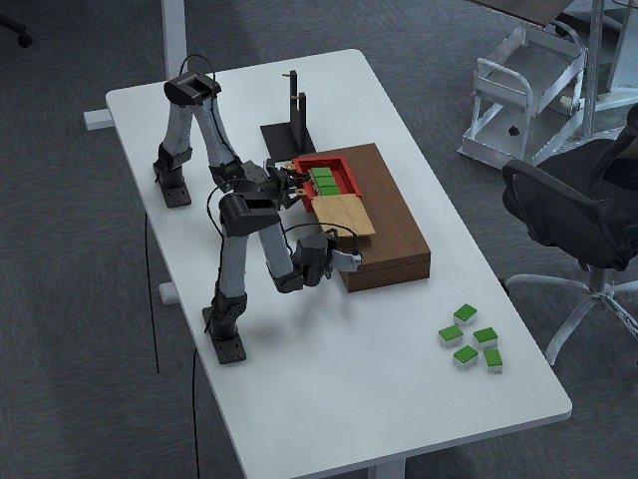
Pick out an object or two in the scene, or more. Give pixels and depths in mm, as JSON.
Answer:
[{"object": "black stand", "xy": [284, 148], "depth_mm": 4585}, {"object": "green mahjong tile", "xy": [466, 310], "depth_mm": 4048}]

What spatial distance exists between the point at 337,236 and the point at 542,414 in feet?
2.27

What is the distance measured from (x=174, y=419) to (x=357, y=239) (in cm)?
110.7

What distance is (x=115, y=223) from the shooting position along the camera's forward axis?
549.9cm

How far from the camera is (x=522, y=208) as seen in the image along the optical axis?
4719 mm

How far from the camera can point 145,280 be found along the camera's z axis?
5.28 meters

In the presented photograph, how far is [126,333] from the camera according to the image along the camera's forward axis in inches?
200.25

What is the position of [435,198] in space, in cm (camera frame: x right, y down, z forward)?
(31.9, -11.4, 443.1)

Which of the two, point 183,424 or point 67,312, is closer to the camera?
point 183,424

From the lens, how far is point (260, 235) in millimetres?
3806

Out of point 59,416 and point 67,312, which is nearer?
point 59,416

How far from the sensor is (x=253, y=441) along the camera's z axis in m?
3.75

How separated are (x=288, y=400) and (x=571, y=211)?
1.34 meters

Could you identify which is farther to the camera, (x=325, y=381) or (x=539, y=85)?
(x=539, y=85)

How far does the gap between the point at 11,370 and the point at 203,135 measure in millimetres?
1224

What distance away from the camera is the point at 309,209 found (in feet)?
13.79

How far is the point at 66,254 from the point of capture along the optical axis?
5.37 m

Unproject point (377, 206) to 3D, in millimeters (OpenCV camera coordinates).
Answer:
(154, -88, 4260)
